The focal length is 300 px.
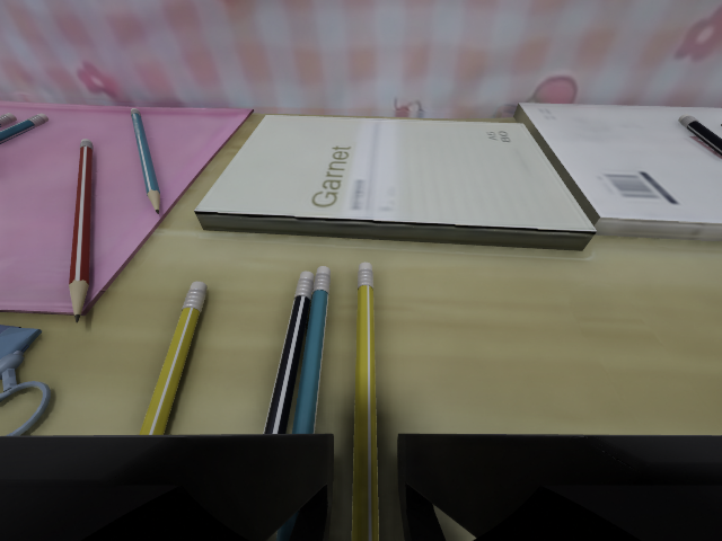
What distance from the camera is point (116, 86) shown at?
28.3 centimetres

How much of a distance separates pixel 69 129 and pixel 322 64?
222mm

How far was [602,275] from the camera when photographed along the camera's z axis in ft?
0.488

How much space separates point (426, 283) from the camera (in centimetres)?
14.5

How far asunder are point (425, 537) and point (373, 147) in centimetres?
20.7

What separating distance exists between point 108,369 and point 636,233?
0.260m

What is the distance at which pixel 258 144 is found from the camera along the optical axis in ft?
0.703

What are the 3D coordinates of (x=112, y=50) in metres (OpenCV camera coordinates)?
(-0.213, -0.189, 0.259)

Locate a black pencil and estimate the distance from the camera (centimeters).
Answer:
(292, 349), 11.3 centimeters

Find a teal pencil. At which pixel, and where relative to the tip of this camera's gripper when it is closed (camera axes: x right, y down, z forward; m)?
(320, 284), offset (-0.019, -0.046, 0.052)

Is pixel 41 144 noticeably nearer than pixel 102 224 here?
No

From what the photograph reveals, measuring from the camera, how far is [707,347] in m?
0.122

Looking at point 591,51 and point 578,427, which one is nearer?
point 578,427

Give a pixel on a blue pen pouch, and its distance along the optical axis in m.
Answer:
(17, 337), 0.119 m

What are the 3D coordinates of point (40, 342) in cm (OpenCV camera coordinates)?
(-13.1, 2.9, 12.3)

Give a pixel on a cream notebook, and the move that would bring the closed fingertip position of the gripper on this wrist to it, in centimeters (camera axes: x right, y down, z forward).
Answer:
(398, 203), offset (1.9, -8.9, 8.3)

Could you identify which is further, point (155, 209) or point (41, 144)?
point (41, 144)

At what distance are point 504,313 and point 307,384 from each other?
0.089m

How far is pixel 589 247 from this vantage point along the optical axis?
0.534ft

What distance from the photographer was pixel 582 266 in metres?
0.153

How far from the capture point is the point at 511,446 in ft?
0.083

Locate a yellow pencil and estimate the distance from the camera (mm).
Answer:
[367,382], 105 mm
